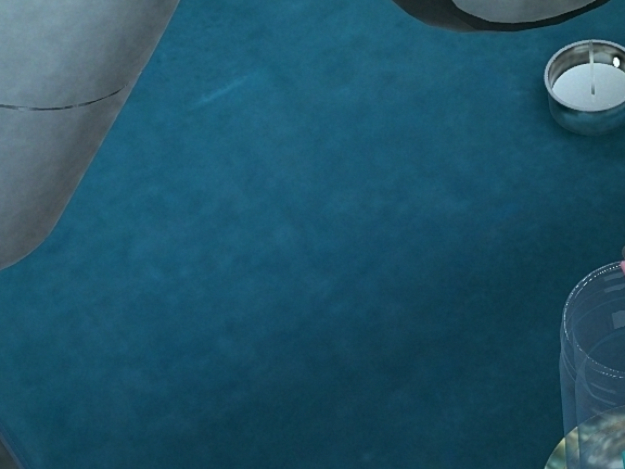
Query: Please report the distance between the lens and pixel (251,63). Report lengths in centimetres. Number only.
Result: 136
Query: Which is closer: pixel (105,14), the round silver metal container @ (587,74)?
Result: pixel (105,14)
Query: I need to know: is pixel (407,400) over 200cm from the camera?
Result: no
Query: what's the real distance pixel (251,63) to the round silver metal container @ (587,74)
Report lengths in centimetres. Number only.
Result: 19
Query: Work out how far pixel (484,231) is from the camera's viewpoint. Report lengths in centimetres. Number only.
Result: 126
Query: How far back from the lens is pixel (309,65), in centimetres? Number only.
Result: 135
